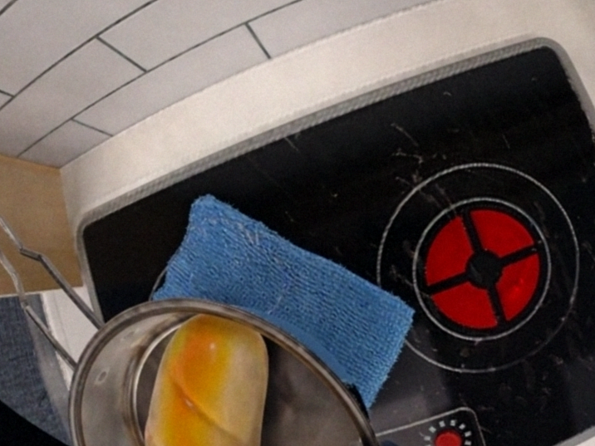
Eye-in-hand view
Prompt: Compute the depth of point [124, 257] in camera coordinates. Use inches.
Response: About 7.7 inches.

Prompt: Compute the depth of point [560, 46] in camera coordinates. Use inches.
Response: About 5.8 inches.

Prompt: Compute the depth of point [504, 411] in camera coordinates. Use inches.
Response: About 5.8 inches.

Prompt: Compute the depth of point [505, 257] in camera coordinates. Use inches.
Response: About 6.0 inches.

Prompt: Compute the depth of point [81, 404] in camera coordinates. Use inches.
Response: About 4.2 inches.

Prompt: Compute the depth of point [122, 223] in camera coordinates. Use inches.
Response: About 7.7 inches.

